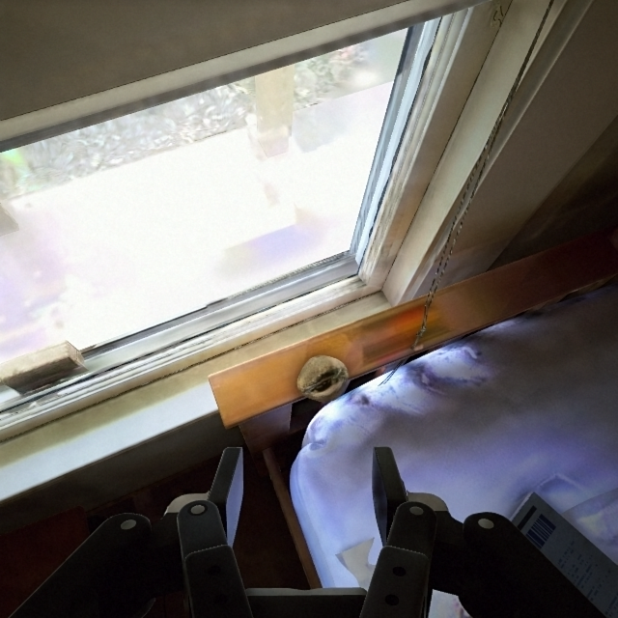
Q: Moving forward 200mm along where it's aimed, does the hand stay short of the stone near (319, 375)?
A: yes
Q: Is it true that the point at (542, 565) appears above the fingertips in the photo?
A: no
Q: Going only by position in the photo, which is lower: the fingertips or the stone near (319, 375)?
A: the fingertips
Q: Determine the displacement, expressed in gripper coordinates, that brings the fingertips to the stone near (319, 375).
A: 12mm right, 97mm down, 350mm forward
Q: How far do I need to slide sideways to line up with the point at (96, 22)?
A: 98mm left
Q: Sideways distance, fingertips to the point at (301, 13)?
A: 4mm left
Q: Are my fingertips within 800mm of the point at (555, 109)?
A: yes
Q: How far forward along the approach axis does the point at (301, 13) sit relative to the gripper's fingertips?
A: about 136mm
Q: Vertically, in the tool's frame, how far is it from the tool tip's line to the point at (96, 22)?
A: 180mm up
